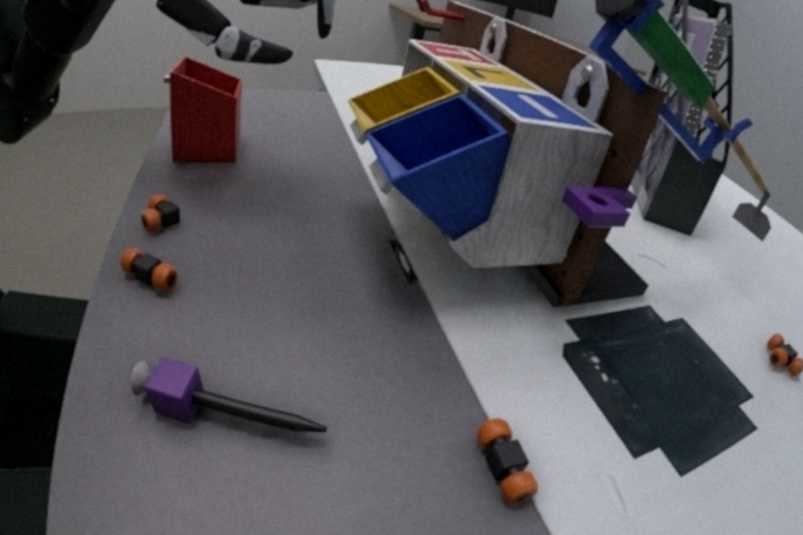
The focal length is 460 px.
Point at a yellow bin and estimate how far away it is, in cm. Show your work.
Pixel: (396, 106)
Edges: (350, 124), (441, 78)
Size in the image = √((441 - 350)² + (124 - 78)²) = 102 px
True size ≈ 8.2 cm
Distance = focal length × true size / size in the image = 460 × 8.2 / 102 = 37.0 cm
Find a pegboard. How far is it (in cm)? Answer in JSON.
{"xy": [607, 203], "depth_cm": 26.7}
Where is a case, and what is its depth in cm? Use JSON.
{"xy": [544, 225], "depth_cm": 31.3}
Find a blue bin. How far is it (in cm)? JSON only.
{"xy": [454, 146], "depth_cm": 33.6}
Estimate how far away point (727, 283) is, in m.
0.46
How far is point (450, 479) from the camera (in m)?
0.21
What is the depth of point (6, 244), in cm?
112.1
